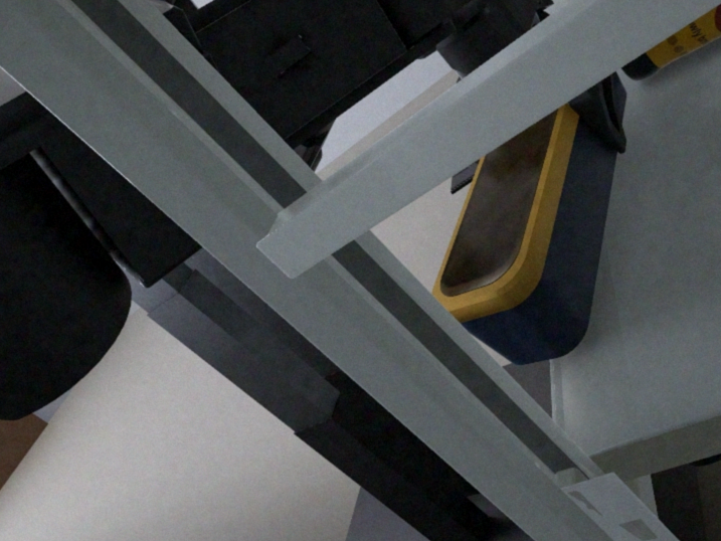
[request] What depth would a depth sensor at the camera report for the surface at 6,137?
[reply] 229 millimetres
[request] Between the surface at 310,397 and the surface at 201,327, how far is it?
[reply] 171 millimetres
[request] What's the range from the camera to the surface at 553,341?
[reply] 351 millimetres
